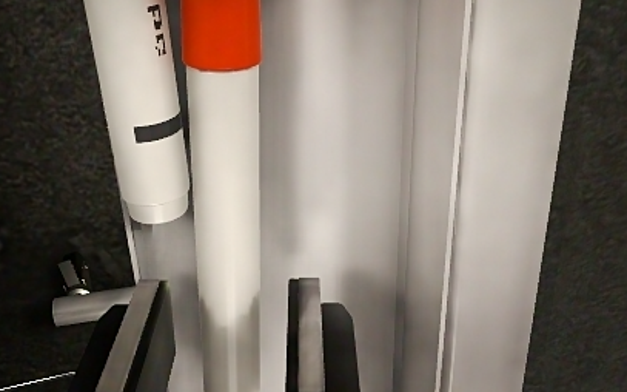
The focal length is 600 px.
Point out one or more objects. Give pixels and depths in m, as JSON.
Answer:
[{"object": "white marker", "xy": [230, 184], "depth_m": 0.127}]

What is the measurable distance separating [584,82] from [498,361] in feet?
2.954

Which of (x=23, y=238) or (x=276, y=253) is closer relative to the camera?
(x=276, y=253)

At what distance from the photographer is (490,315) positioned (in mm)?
149

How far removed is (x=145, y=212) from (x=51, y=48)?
0.696m

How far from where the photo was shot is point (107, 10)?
0.106 m

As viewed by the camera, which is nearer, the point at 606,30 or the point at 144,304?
the point at 144,304

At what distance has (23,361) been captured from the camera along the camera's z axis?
91.8 cm

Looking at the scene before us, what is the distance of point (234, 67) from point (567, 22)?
66mm

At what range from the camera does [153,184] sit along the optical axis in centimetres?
12.3

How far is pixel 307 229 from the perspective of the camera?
15.4cm

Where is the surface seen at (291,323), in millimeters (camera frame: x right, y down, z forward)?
(-5, 26, 126)

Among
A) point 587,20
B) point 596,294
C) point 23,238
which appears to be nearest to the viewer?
point 23,238

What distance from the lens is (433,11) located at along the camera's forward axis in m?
0.126

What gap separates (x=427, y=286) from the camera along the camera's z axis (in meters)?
0.151

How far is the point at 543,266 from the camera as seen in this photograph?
1093mm

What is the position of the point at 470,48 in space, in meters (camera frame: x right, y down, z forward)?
(0.031, -0.029, 0.118)

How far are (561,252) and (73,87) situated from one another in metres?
0.856
